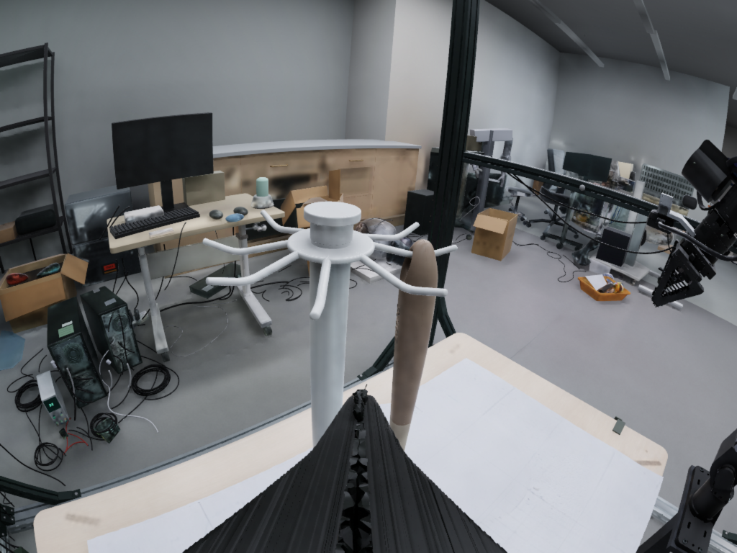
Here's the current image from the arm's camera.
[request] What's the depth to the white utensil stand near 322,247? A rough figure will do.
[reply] 15 cm.
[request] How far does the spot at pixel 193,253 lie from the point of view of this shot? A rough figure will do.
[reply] 179 cm.
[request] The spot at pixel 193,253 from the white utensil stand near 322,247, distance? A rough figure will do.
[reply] 189 cm.
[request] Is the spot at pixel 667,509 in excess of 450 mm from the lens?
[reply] Yes.
